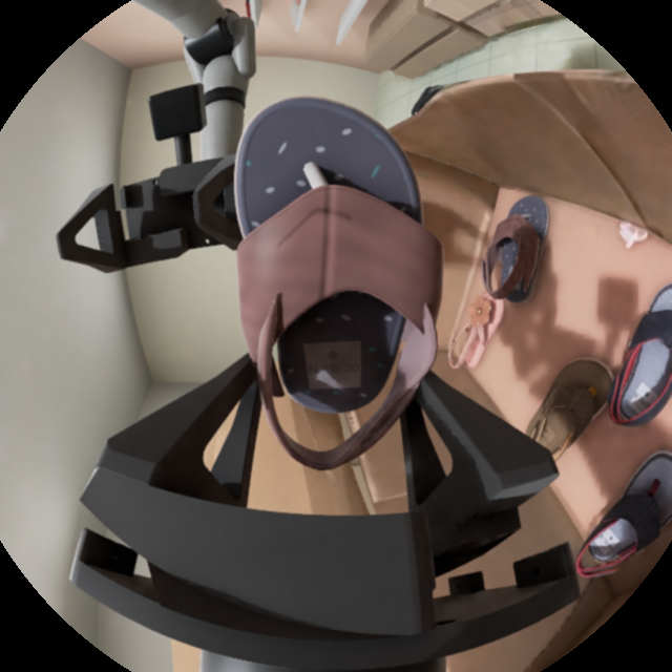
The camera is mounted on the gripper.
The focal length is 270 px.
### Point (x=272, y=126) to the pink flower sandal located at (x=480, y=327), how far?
34.4cm.

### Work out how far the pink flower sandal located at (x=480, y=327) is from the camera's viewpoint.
33.0cm.

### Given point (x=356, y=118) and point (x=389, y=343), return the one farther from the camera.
Point (x=389, y=343).

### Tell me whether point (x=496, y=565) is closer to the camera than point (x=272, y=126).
No.

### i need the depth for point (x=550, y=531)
16.3cm.

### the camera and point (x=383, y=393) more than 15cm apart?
Yes.

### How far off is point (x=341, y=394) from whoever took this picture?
12.8cm.

